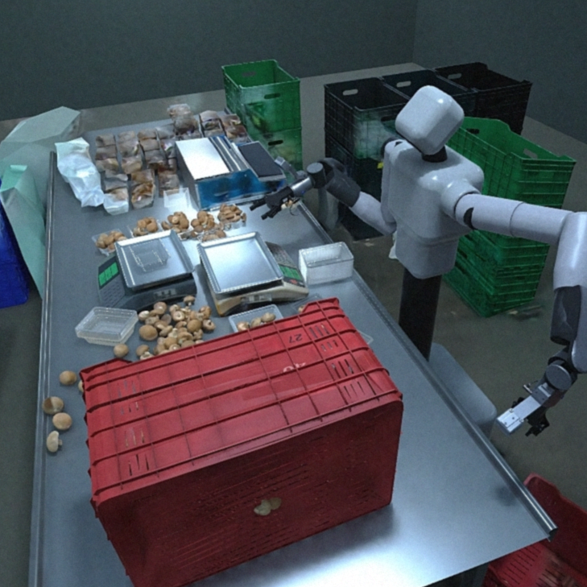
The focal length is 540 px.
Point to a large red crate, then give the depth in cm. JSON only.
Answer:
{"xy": [178, 408], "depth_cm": 102.3}

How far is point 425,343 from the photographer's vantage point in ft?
6.42

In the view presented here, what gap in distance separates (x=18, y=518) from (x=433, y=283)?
5.985 feet

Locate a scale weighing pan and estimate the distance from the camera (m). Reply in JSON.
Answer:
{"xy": [231, 258], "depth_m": 1.944}

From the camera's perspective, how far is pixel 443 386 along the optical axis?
1.52 metres

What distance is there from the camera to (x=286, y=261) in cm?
202.4

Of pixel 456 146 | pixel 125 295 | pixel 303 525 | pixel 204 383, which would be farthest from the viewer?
pixel 456 146

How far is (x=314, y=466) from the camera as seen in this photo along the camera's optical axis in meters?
1.06

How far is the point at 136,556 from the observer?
3.325ft

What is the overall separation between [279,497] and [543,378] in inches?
24.53

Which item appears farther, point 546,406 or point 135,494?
point 546,406

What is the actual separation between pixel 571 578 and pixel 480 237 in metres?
1.59

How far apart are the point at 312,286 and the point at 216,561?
1.05 meters

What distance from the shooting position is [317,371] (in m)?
1.09

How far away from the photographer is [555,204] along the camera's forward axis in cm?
261.1

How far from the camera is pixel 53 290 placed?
6.625ft

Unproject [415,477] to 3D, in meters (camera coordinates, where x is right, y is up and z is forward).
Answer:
(0.300, -0.452, 1.314)

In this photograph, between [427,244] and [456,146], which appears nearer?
[427,244]

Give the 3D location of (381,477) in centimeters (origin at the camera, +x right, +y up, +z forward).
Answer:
(19.2, -40.4, 117.3)
